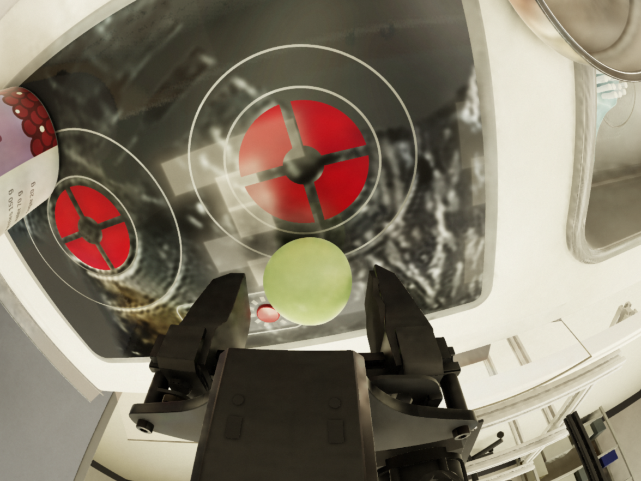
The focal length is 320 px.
How much farther the green pear at <308, 278> is than the spot at <459, 421> from the camera: 0.04 m.
The distance from the green pear at <308, 278> to the spot at <590, 254> is 0.17 m.
Of the pair the spot at <342, 469> and the spot at <552, 79>, the one farther out is the spot at <552, 79>.
The spot at <68, 351> sits 0.20 m from the camera.
Of the spot at <200, 293> and the spot at <80, 91>, the lower depth value goes to the spot at <80, 91>.
